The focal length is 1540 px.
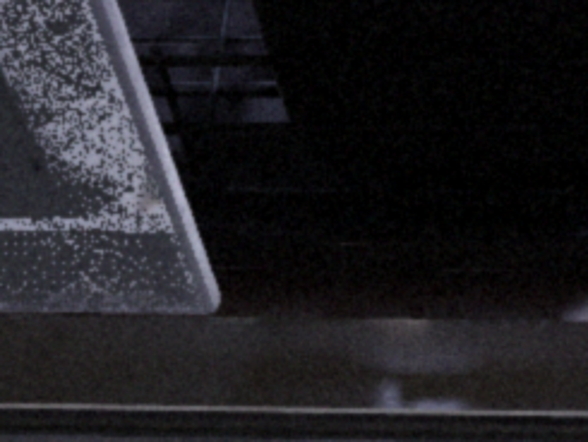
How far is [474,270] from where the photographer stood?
0.417 m

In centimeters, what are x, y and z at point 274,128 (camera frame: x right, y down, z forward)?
(-0.5, -2.3, 39.3)

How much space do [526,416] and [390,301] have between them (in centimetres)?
13.9

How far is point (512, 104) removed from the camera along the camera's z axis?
0.382 metres

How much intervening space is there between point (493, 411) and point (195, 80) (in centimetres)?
20.6

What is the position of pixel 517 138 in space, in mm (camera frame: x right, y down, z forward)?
(57, -21, 395)

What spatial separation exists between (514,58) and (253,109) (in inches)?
4.44

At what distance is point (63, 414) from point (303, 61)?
0.114 meters

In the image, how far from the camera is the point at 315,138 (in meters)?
0.404

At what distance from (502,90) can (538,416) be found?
0.119 metres

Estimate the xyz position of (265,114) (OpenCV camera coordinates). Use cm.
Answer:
(-0.8, -3.1, 45.2)

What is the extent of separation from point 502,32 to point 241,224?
9.6 cm

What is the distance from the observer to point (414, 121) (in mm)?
393

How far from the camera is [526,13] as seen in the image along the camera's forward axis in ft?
1.154

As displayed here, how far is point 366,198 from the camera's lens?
16.35 inches

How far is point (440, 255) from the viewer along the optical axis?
16.25 inches

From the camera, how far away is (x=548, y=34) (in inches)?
14.08

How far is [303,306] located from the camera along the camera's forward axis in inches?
16.57
